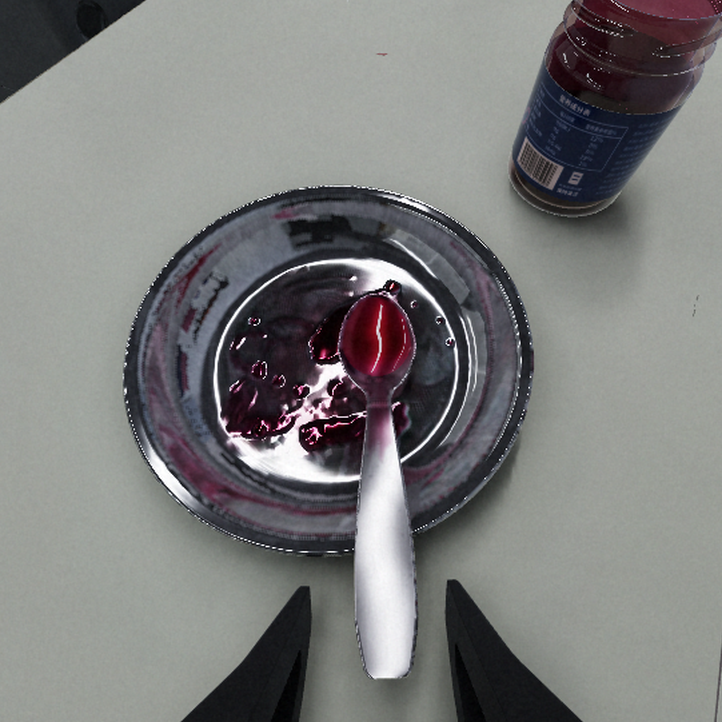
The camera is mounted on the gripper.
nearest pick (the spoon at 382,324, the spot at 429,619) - The spot at 429,619.
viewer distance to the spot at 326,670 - 123 millimetres.
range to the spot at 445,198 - 199 millimetres.
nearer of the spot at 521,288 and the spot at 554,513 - The spot at 554,513.
